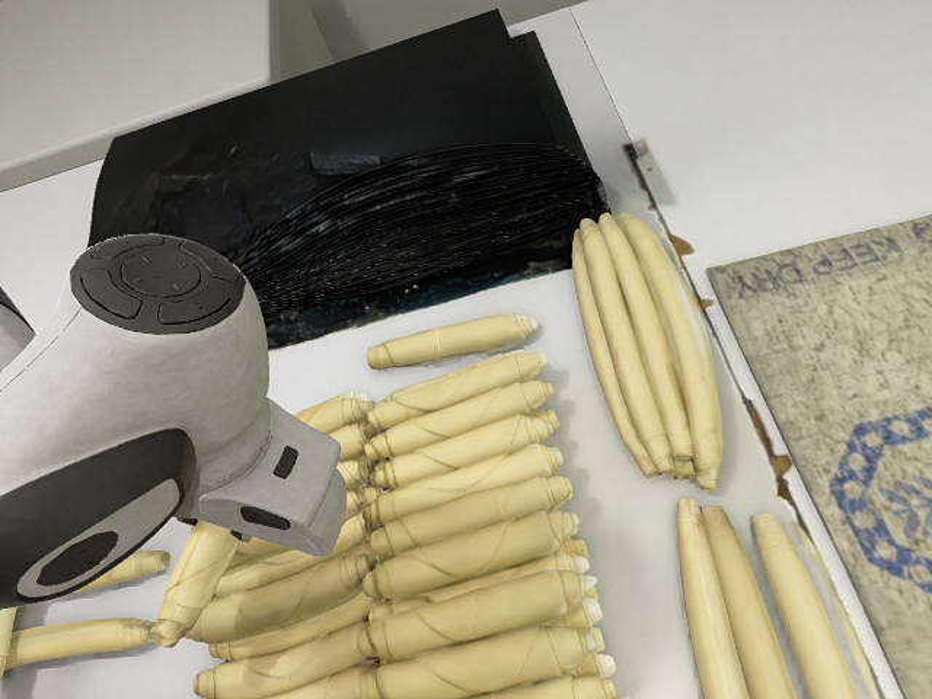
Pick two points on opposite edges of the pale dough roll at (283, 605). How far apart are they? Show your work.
Physical size ~ 4.1 cm
Edges: (276, 581), (290, 625)
Size in the image = sqrt((290 - 276)**2 + (625 - 581)**2) = 46 px
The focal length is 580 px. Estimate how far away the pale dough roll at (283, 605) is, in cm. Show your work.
Depth = focal length * physical size / size in the image = 580 * 4.1 / 46 = 51.7 cm
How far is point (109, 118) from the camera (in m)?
1.043
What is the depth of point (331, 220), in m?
0.699
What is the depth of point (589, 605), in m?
0.460
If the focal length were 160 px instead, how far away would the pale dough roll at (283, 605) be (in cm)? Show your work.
Depth = focal length * physical size / size in the image = 160 * 4.1 / 46 = 14.3 cm
